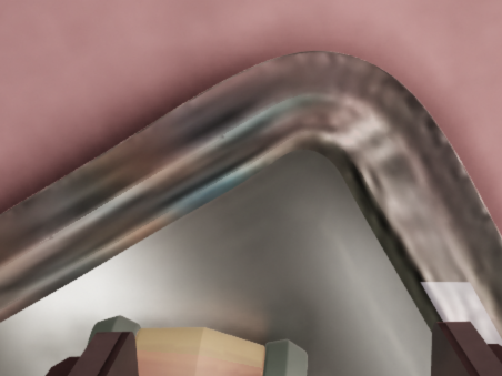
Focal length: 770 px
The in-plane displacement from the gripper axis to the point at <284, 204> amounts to 0.1cm to the right and 1.9cm up.
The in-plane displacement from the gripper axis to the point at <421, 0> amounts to 4.0cm to the right and 7.7cm up.
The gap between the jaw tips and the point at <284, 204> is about 8.3cm.
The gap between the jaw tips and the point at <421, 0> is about 12.0cm.
